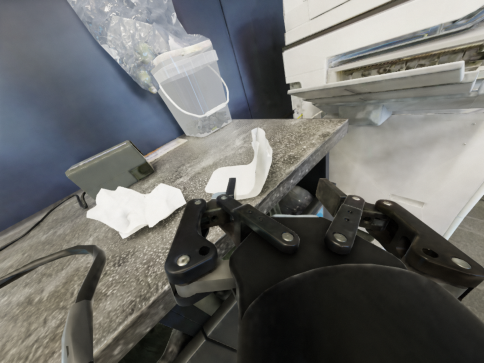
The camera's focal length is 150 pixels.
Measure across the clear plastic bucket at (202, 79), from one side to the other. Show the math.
Actual size: about 23.9 cm
Edges: (166, 104), (225, 84)
Apparent size = sqrt((225 - 166)^2 + (104 - 84)^2) = 62 px
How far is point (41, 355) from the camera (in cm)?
15.5
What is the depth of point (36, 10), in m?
0.410
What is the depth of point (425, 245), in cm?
7.8
